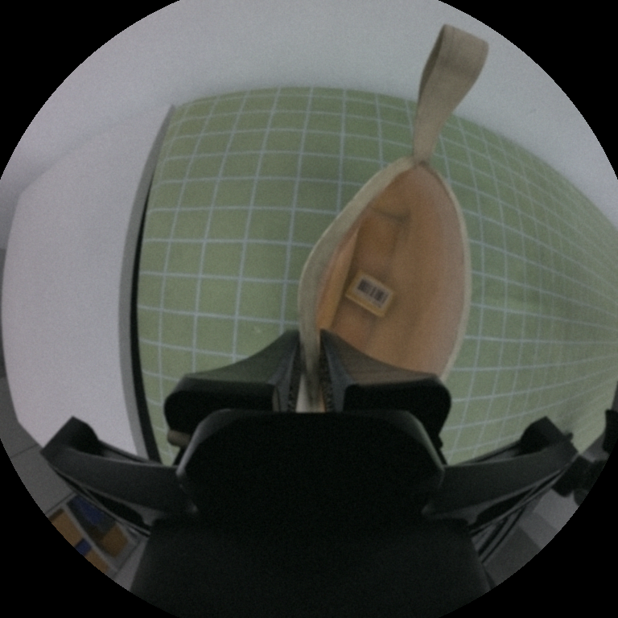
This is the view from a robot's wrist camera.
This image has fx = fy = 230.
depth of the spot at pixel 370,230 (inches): 7.4
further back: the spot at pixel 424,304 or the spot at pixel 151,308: spot at pixel 151,308
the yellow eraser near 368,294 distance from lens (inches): 6.5
